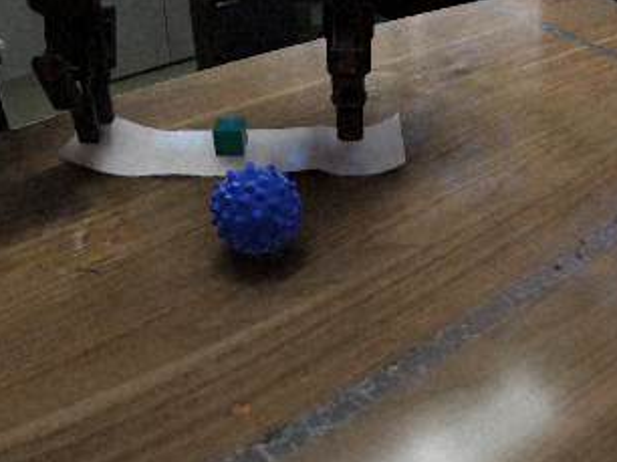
Find the true width of the blue spiky ball. (in inches) 2.4 inches
Depth to the blue spiky ball, please. (in inches) 15.3 inches
